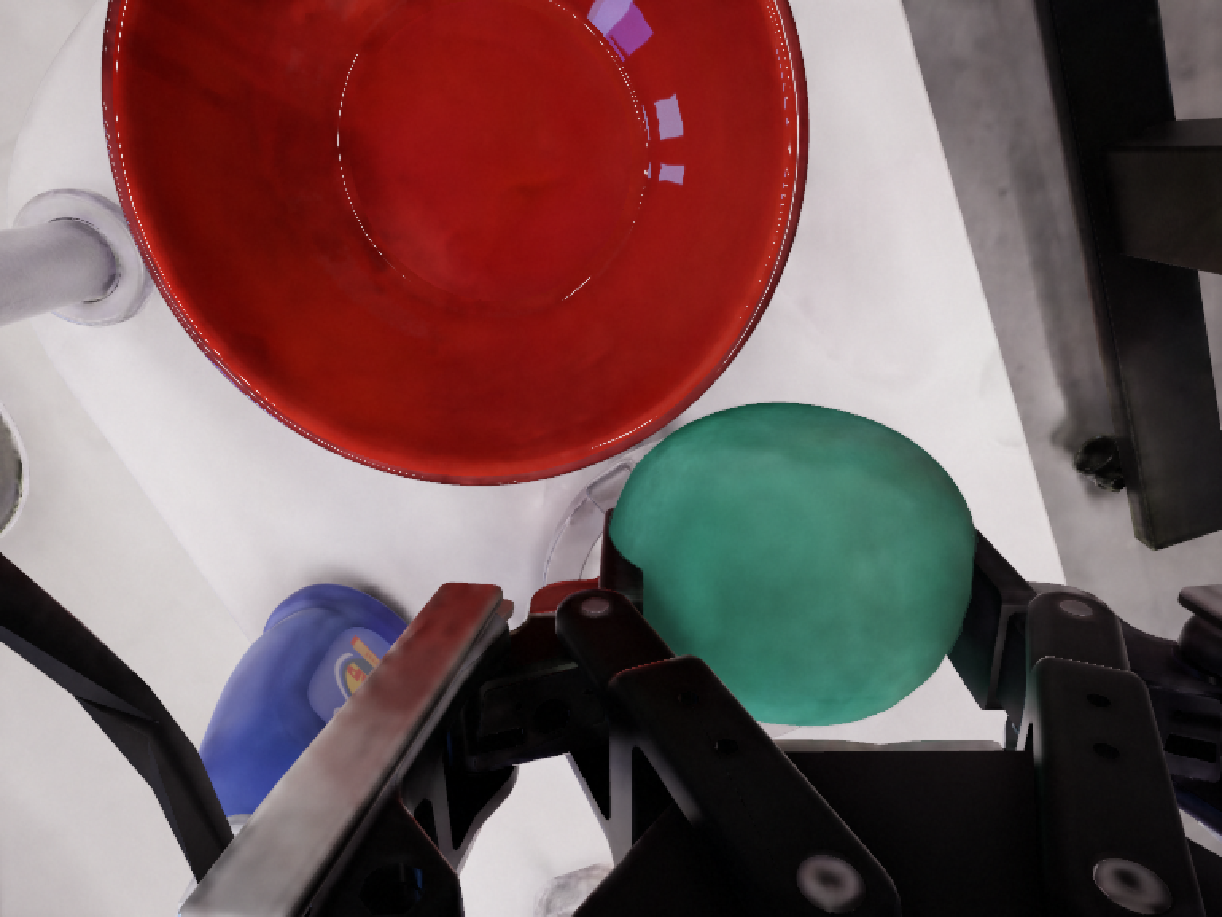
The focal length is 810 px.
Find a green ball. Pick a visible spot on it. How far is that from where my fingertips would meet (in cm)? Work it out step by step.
Where the fingertips would meet: at (773, 542), depth ≈ 17.1 cm
Green ball: at (799, 527), depth ≈ 12.7 cm
Forward = object depth − fingertip depth = 12.7 − 17.1 = -4.4 cm
Right of the fingertips ≈ -0.5 cm
Down from the fingertips ≈ -0.7 cm
Straight-line distance = √(forward² + right² + down²) = √((-4.4)² + (-0.5)² + (-0.7)²) = 4.5 cm
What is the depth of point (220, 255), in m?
0.207
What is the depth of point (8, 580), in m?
0.067
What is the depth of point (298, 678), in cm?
25.4
